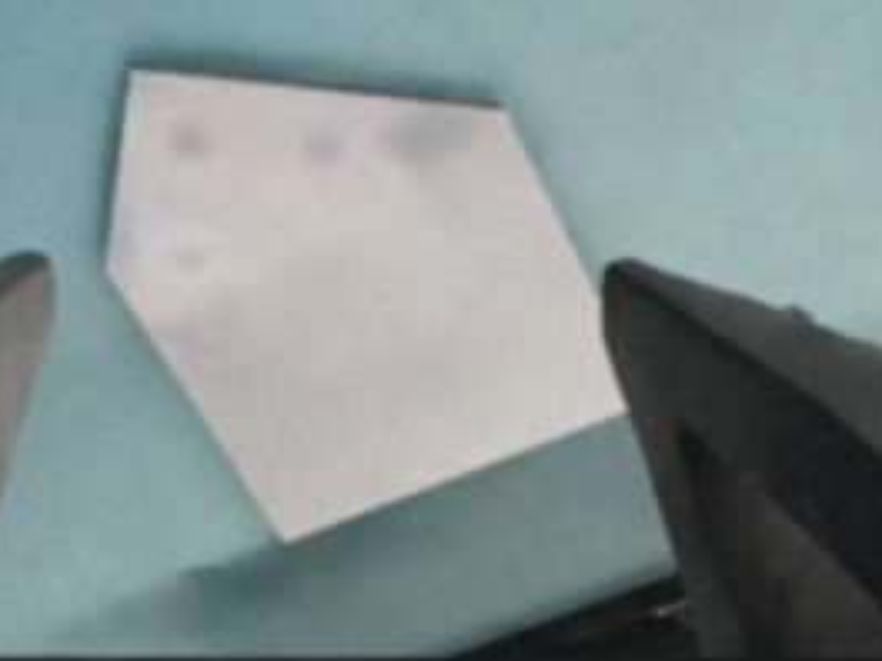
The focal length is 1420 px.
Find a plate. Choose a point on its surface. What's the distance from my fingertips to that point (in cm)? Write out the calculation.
Where the fingertips would meet: at (325, 278), depth ≈ 16.5 cm
Plate: at (305, 338), depth ≈ 23.2 cm
Forward = object depth − fingertip depth = 23.2 − 16.5 = 6.7 cm
Right of the fingertips ≈ -0.3 cm
Down from the fingertips ≈ 0.8 cm
Straight-line distance = √(forward² + right² + down²) = √(6.7² + (-0.3)² + 0.8²) = 6.8 cm
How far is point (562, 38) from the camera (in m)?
0.207
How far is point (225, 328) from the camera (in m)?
0.231
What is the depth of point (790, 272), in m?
0.231
